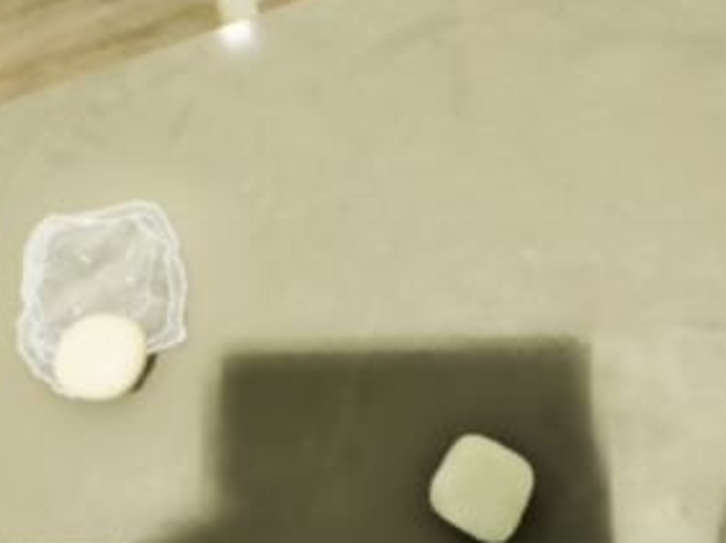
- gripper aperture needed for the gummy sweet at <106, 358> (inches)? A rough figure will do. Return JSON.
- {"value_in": 1}
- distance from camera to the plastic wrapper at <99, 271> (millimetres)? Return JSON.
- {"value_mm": 204}
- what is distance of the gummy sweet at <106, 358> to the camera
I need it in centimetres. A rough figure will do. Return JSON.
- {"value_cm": 18}
